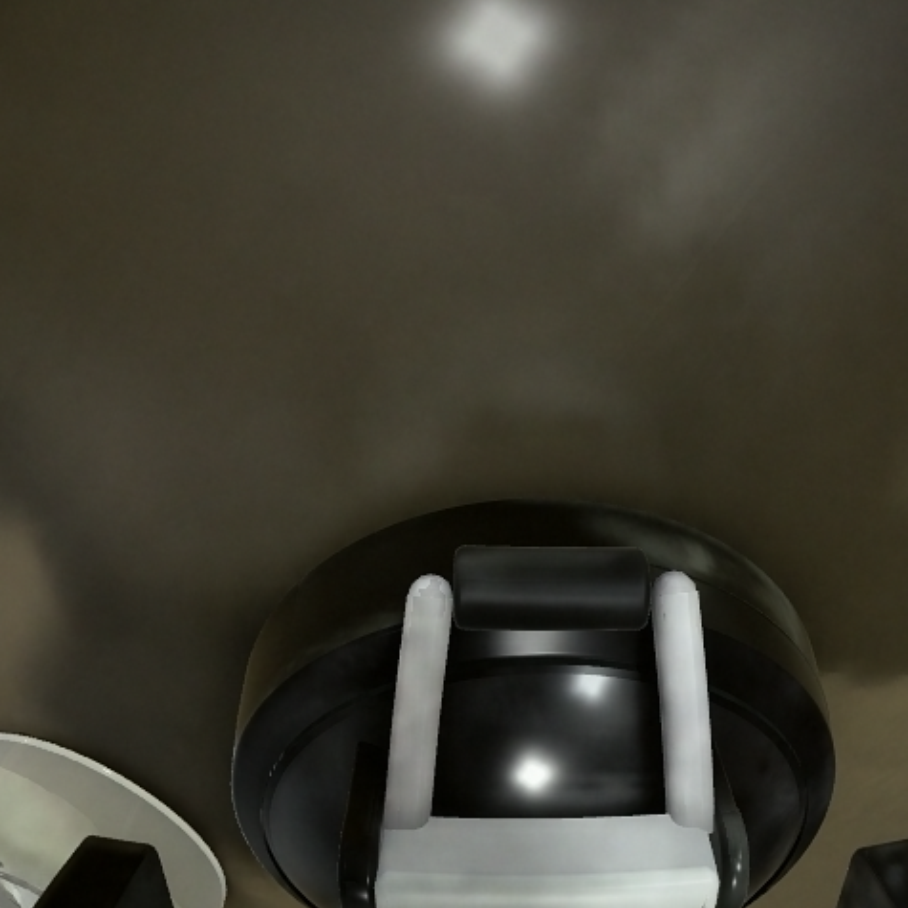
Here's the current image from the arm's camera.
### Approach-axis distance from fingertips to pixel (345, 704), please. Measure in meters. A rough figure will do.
0.02 meters.

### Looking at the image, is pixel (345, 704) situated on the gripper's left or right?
Left.

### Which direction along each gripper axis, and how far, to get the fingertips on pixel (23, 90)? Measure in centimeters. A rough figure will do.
6 centimeters left, 9 centimeters up and 2 centimeters forward.

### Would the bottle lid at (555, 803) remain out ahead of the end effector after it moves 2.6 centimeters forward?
No.

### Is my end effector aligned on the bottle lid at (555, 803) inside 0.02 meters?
Yes.

